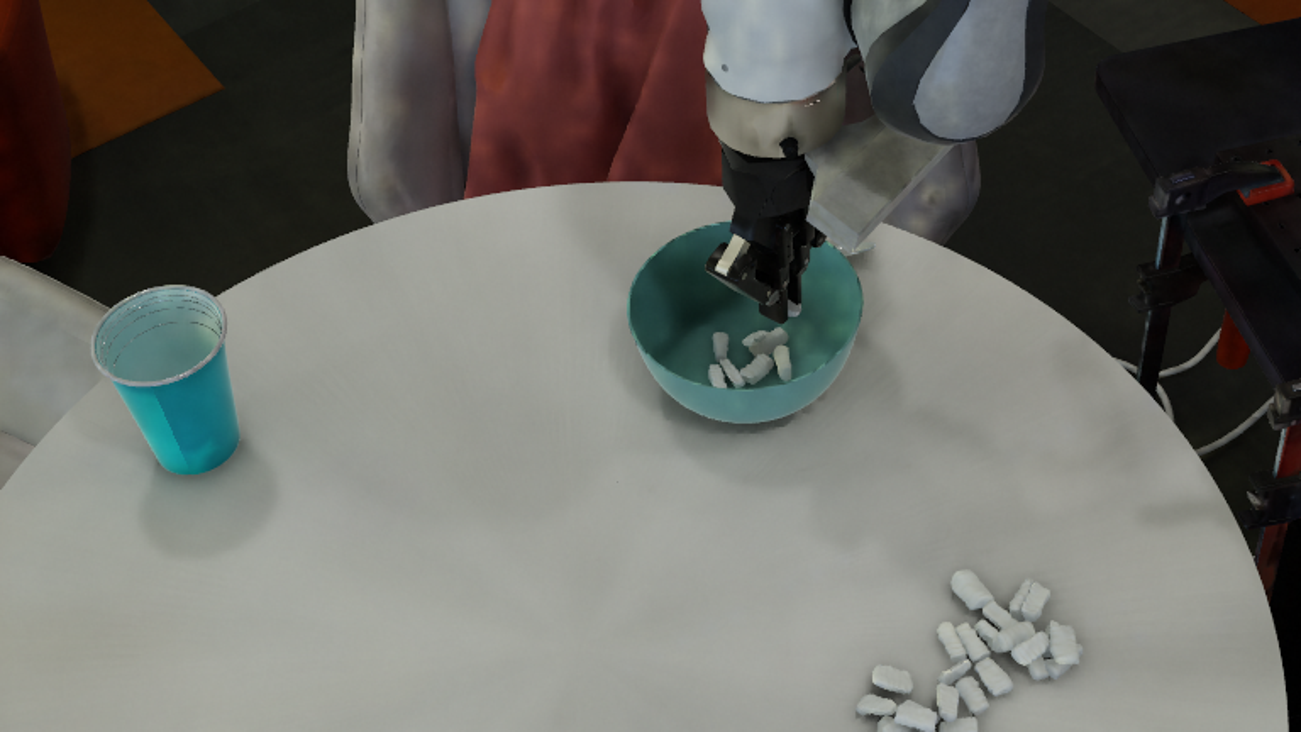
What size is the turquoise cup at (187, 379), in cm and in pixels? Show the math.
True span ≈ 13.7 cm
Edge pixels: (132, 295), (235, 451)
Span in the image = sqrt((235 - 132)^2 + (451 - 295)^2) = 187 px
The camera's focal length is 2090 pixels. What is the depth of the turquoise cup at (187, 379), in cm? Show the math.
Depth = focal length * true span / span in the image = 2090 * 13.7 / 187 = 153.1 cm
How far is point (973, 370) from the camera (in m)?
1.530
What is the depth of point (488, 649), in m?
1.393
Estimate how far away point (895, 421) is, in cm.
150.3
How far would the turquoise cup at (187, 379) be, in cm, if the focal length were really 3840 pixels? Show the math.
Depth = focal length * true span / span in the image = 3840 * 13.7 / 187 = 281.3 cm
